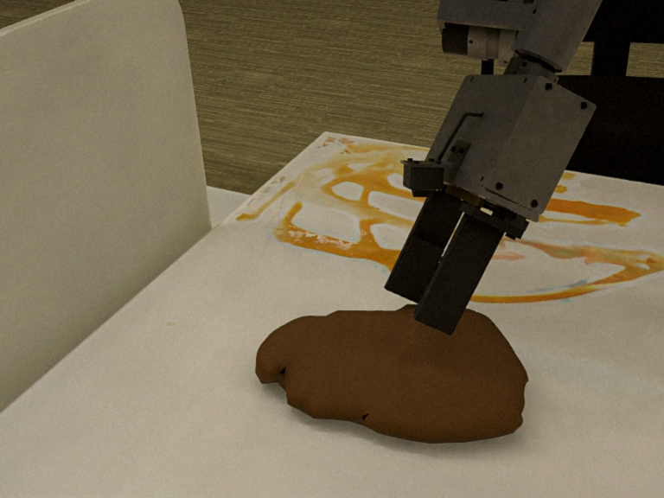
**What's the distance from my viewpoint to the orange swirls near [642, 260] in meters?**
about 0.781 m

**Which one is more distant from the lens: the spot at pixel [129, 10] or the spot at pixel [595, 148]?**
the spot at pixel [595, 148]

**what is distance of the spot at pixel [102, 180] to the camera
I need it in meters.**
about 0.711 m

**I'd like to know the distance between the orange swirls near [642, 260] and the spot at pixel [613, 118]. I need it in meters.**
about 0.935 m

**Camera distance of the spot at pixel [613, 118] in meters?**
about 1.643 m

**The spot at pixel [22, 357] or the spot at pixel [605, 103], which one's closer?**
the spot at pixel [22, 357]

